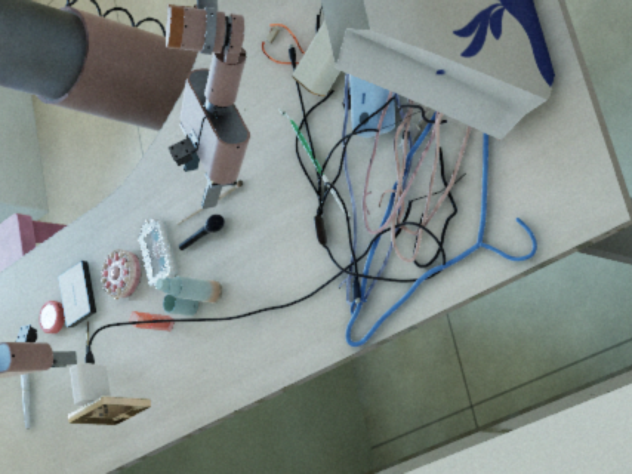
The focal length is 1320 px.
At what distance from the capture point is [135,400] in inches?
72.90

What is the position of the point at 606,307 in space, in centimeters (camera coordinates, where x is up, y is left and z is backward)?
(-13.0, -53.8, -244.6)

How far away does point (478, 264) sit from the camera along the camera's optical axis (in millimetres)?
1716

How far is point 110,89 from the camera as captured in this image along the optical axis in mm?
2331

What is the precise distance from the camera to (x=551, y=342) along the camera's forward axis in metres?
2.516

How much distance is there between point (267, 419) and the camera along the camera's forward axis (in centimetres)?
259.0

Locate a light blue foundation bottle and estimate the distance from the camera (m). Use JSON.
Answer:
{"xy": [194, 291], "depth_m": 2.003}

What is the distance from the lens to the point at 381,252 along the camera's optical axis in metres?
1.833

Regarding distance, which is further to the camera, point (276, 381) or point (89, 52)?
point (89, 52)

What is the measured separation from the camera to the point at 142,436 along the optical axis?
2.127 metres

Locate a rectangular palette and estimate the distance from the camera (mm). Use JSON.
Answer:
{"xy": [79, 277], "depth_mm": 2277}

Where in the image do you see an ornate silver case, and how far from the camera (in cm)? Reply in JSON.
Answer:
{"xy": [162, 259], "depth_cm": 213.2}

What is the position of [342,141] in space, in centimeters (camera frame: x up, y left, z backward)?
(13.5, -3.8, -185.6)

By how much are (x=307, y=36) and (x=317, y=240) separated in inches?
12.51

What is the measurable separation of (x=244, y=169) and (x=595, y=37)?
862 mm

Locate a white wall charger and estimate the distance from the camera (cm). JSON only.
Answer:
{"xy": [85, 393], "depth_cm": 181.8}

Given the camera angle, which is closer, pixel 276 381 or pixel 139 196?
pixel 276 381

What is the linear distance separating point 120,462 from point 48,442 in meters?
0.206

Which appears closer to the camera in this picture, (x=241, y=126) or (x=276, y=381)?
(x=241, y=126)

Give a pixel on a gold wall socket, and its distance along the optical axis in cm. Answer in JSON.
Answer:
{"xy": [117, 414], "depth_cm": 190.8}

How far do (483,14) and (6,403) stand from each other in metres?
1.244

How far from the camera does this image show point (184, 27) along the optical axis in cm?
165.8
